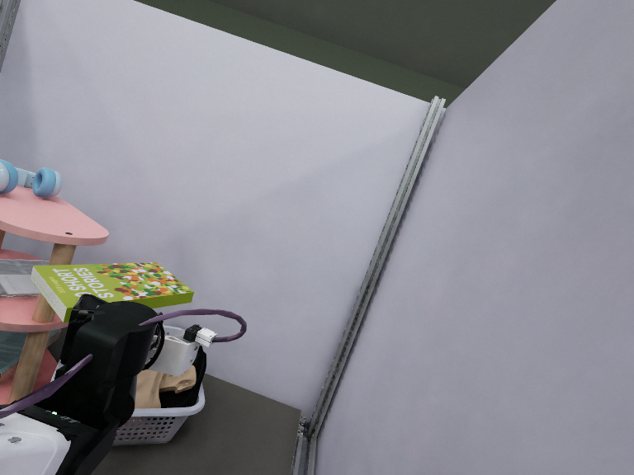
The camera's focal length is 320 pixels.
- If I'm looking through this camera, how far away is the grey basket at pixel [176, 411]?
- About 60.2 centimetres.
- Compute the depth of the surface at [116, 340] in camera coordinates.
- Maybe 27.8 centimetres.
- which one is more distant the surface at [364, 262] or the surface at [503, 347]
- The surface at [364, 262], it's more distant.
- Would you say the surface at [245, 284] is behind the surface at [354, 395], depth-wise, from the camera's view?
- Yes.
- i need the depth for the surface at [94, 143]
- About 90.7 centimetres.
